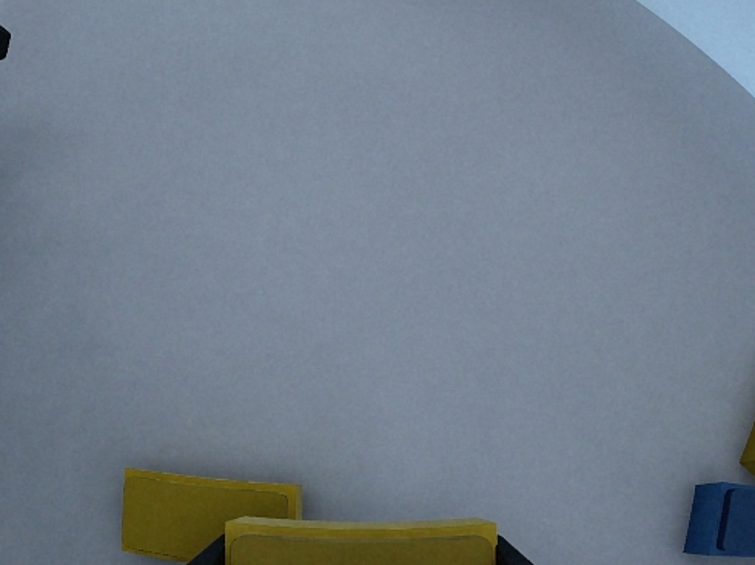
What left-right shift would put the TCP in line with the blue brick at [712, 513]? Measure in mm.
144 right

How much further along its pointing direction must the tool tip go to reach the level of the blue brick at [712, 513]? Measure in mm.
26

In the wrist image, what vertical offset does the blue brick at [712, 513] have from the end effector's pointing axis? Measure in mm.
36 down

